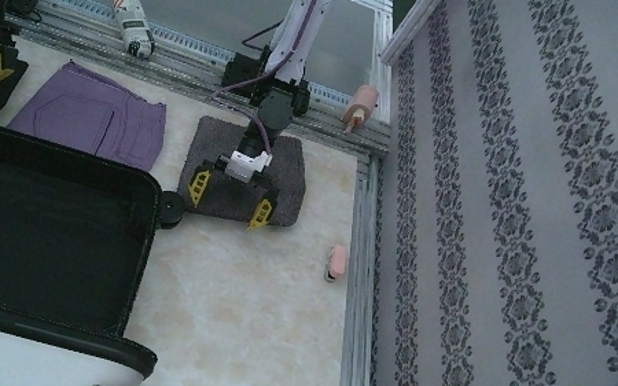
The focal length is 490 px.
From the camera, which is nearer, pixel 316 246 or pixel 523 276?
pixel 523 276

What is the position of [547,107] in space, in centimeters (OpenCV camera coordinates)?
(32.5, -11.7, 70.4)

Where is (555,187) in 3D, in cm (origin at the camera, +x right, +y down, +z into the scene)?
(30.7, -0.7, 64.4)

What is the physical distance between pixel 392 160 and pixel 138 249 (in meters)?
0.611

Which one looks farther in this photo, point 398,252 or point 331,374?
point 398,252

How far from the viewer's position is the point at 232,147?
96.2cm

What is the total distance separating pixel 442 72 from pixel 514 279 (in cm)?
52.3

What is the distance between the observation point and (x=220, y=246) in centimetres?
88.0

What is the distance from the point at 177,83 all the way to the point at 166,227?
14.52 inches

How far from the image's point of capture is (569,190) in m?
0.621

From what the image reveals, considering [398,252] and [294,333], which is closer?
[294,333]

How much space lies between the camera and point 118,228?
0.804m

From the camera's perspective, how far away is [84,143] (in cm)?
86.4

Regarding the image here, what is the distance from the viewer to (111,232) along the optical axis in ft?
2.611

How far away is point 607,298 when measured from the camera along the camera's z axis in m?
0.527

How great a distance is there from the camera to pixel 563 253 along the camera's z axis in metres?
0.599

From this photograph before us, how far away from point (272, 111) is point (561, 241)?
433mm

